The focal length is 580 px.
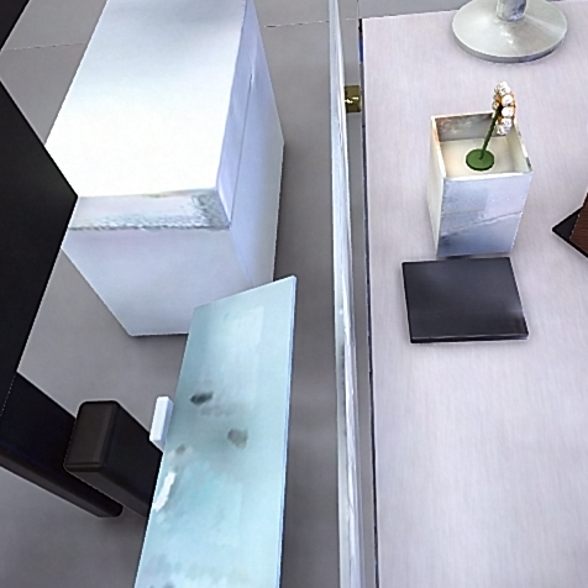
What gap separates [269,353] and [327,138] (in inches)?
17.98

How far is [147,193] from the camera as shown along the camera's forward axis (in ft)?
1.408

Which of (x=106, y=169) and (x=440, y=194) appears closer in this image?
(x=106, y=169)

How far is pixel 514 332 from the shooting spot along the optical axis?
547 mm

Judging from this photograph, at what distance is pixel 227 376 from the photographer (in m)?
0.372

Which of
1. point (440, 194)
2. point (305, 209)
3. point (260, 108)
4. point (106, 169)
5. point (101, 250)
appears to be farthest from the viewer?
point (305, 209)

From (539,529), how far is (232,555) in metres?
0.284

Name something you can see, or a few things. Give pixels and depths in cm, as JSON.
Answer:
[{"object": "large white box", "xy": [158, 69], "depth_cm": 50.7}, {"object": "sunflower decoration", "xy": [504, 113], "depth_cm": 48.8}, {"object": "black notebook", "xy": [463, 313], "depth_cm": 56.7}, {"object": "square open-topped container", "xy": [458, 201], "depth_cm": 53.6}]

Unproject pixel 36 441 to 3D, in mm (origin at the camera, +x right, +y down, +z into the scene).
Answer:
(-171, 97, 401)

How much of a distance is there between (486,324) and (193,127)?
32.7cm

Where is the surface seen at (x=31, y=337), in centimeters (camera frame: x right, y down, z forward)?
(-28.2, 4.6, 64.3)

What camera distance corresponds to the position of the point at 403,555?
47.3 centimetres

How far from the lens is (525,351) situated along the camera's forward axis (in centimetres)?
54.7

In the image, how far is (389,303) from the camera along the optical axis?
0.598 meters

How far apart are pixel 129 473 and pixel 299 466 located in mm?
155

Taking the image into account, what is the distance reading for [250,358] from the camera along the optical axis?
1.204 ft

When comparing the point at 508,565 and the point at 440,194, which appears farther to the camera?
the point at 440,194

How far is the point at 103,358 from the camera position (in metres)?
0.615
